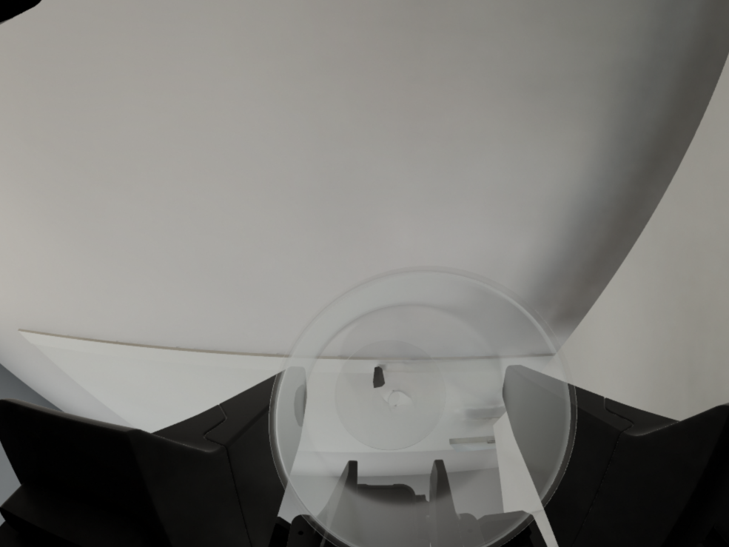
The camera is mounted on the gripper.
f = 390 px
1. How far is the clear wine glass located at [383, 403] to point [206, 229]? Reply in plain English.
The Euclidean distance from the clear wine glass located at [383, 403] to point [206, 229] measures 55.6 centimetres.
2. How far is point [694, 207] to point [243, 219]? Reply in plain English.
The Euclidean distance from point [694, 207] to point [243, 219] measures 58.8 centimetres.
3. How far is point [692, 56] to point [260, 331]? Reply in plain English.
The Euclidean distance from point [692, 56] to point [260, 331] measures 95.1 centimetres.
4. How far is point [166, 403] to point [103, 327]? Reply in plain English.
The Euclidean distance from point [166, 403] to point [103, 327] measures 51.0 centimetres.
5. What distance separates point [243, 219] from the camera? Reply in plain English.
From the lens, point [243, 219] is about 58.4 centimetres away.
